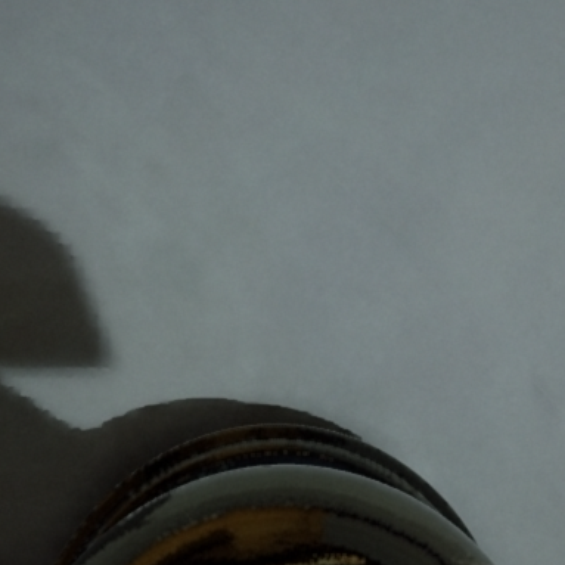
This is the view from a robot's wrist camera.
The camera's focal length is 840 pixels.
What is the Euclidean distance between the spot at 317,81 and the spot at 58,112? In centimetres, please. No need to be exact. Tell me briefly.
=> Around 4cm, point to point.
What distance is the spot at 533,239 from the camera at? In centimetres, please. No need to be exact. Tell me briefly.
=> 14cm, roughly.
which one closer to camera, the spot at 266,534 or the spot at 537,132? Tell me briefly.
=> That's the spot at 266,534.
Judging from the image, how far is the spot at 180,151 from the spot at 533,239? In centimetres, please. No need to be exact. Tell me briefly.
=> Close to 6cm.
